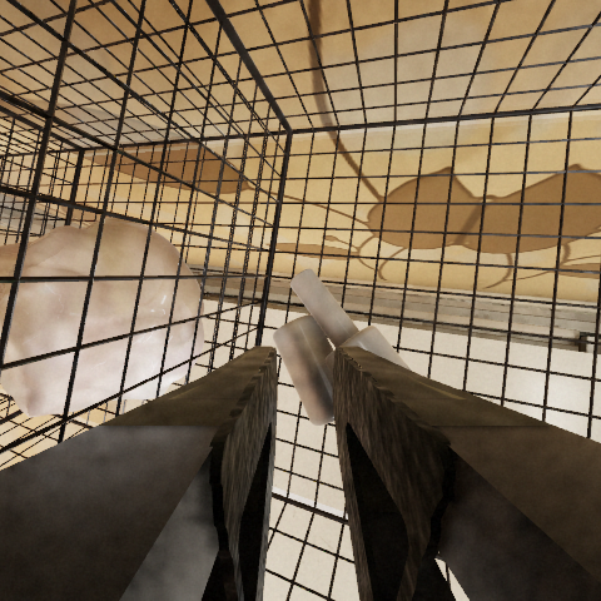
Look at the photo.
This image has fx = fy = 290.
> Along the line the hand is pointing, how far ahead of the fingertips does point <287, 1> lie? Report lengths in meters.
0.020 meters.
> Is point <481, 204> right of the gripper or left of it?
Right.
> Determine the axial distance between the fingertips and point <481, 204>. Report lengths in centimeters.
3.1 centimeters.
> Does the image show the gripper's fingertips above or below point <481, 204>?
Below.
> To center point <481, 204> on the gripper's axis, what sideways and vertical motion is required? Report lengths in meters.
0.055 meters right, then 0.038 meters up.
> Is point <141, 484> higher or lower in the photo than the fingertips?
Lower.
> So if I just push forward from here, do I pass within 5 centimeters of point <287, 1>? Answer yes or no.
No.
